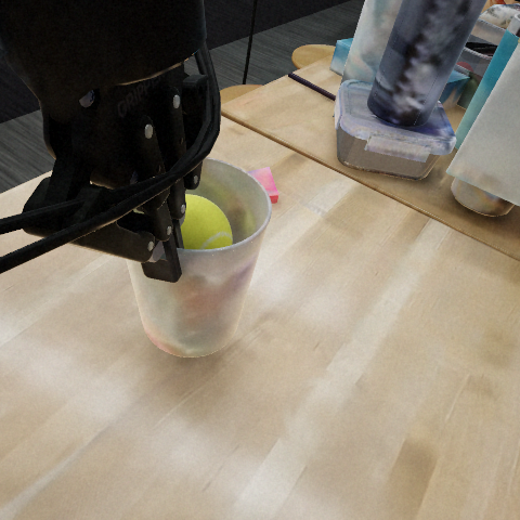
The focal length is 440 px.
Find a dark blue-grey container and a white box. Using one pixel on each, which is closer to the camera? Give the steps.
Dark blue-grey container: at (426, 63), depth ≈ 52.7 cm
White box: at (515, 156), depth ≈ 47.8 cm
Depths: 47.8 < 52.7
Closer: white box
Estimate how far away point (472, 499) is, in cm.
32.1
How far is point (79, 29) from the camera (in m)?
0.129
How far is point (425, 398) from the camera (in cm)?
37.6
